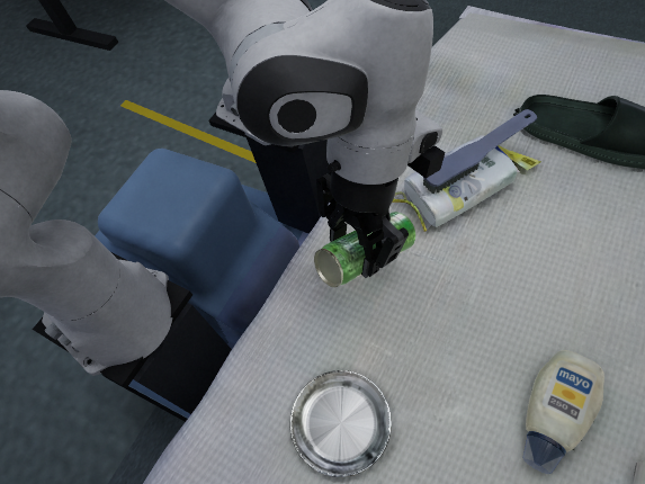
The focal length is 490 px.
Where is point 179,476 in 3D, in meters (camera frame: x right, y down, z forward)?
(-0.191, 0.314, 0.651)

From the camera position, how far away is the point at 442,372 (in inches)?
26.56

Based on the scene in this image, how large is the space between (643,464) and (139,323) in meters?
0.670

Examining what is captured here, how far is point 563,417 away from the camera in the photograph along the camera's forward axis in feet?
1.915

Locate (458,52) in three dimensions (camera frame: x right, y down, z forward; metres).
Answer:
(0.285, -0.396, 1.011)

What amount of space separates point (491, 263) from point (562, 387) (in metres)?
0.212

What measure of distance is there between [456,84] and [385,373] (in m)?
0.595

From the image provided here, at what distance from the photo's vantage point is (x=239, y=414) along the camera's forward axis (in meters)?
0.682

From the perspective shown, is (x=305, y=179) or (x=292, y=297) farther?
(x=305, y=179)

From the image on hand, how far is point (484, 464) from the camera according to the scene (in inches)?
23.96

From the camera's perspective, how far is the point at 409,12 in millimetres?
375

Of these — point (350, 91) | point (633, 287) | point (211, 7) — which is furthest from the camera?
point (633, 287)

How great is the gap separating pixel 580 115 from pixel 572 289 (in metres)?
0.343

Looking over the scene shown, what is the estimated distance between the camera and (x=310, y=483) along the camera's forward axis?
0.624 metres

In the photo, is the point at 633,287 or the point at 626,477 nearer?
the point at 626,477

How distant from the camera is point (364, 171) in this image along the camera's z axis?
481 millimetres

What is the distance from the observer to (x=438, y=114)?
0.927 metres
